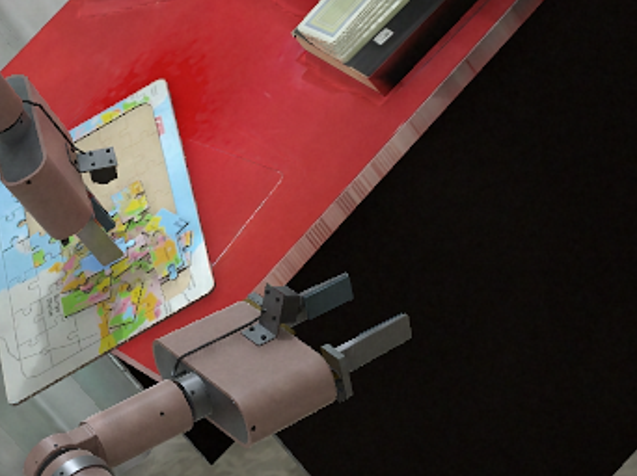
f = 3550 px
Prompt: What depth does the camera see the puzzle board @ (15, 296) at in metres? Tell me briefly.
Response: Depth: 3.32 metres.

Prompt: How long would a straight line from the puzzle board @ (15, 296) to the surface at (12, 8) be in metres? Tell me briefly.
Response: About 0.44 metres apart.

Prompt: Compute the depth of the surface at (395, 289) in camera coordinates. I need it in metres. Tell me briefly.
Response: About 3.30 metres from the camera.

Prompt: Say whether the surface at (51, 469) is located less than 4.5 metres from the camera that shot this. Yes or no?
Response: Yes.

Prompt: More than 9 metres between the camera and the surface at (12, 8)? Yes or no?
Response: No.

Prompt: Please determine whether the surface at (405, 317) is closer to the camera than the surface at (574, 233). Yes or no?
Response: Yes.

